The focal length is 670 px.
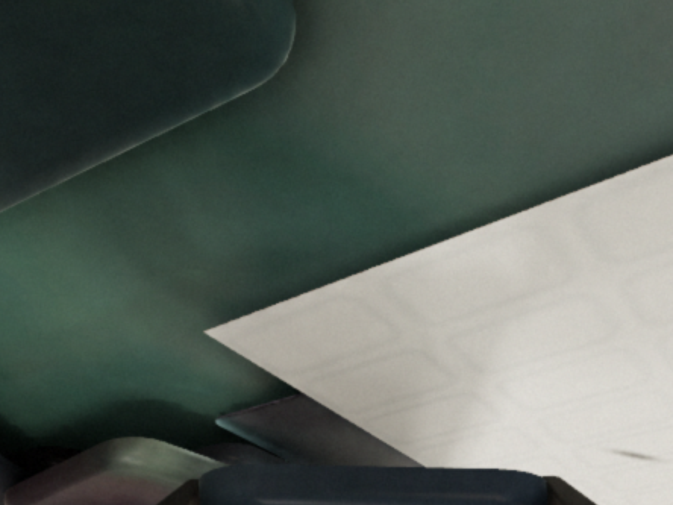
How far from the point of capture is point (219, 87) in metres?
0.081

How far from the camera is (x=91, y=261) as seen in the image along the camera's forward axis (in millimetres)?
120

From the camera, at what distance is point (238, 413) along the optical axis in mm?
166

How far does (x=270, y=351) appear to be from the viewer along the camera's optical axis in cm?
13.9

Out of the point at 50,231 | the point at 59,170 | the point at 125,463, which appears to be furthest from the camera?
the point at 125,463

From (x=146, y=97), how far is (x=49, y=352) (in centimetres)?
8.5

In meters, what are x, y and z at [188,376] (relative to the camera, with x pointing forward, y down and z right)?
(0.156, 0.028, -0.034)

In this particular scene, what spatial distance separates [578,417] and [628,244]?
0.233 feet

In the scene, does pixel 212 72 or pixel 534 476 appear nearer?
pixel 212 72

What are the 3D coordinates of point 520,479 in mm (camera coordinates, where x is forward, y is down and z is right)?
(99, 34, 27)

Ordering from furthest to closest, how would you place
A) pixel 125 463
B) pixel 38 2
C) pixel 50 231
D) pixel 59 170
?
pixel 125 463
pixel 50 231
pixel 59 170
pixel 38 2

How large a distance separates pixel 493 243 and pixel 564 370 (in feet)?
0.167

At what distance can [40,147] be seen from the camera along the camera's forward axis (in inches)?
3.50

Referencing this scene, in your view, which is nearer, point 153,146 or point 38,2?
point 38,2

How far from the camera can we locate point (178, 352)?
0.481ft

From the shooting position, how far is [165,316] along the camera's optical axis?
135mm

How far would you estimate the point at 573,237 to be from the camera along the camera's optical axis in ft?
0.355

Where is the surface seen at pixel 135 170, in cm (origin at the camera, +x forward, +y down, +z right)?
(10.2, -1.2, -3.0)

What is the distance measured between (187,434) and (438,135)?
122 mm

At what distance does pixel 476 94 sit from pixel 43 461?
158 millimetres

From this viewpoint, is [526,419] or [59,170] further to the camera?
[526,419]

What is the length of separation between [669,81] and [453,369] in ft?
0.255

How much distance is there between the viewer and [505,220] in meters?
0.105
